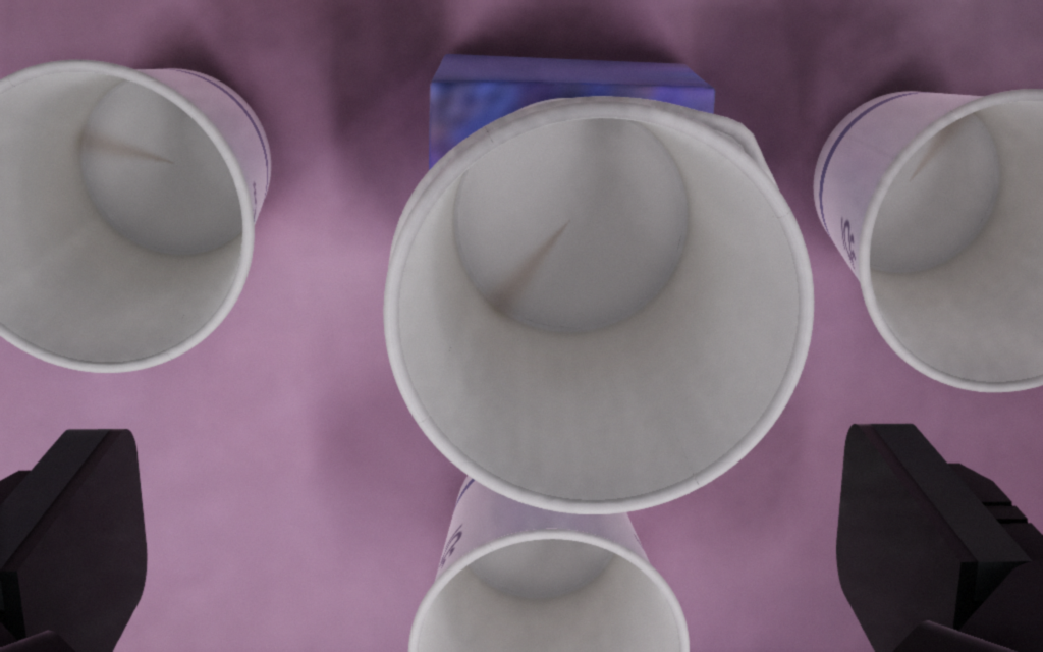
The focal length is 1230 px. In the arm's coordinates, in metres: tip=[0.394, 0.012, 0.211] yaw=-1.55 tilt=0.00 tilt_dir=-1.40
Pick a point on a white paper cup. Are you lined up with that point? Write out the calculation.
White paper cup: at (165, 196)
Spot straight below the gripper: (492, 232)
Offset right in the image ≈ -0.096 m
Offset up in the image ≈ -0.008 m (as if seen from straight overhead; perspective puts the point's pixel above the landing spot)
Image right, in the arm's axes = (cos(yaw), sin(yaw)) = (cos(-1.55), sin(-1.55)) = (0.021, -1.000)
Image up, in the arm's axes = (-sin(yaw), cos(yaw)) = (1.000, 0.021)
Move = offset right · image right + offset up · image up = -0.096 · (0.021, -1.000) + (-0.008) · (1.000, 0.021) = (-0.010, 0.096) m
New position = tip + move = (0.394, 0.012) + (-0.010, 0.096) = (0.384, 0.108) m
Distance to move = √((-0.010)² + 0.096²) = 0.097 m
Lined up (within 0.02 m)? 0.097 ≥ 0.02, so no
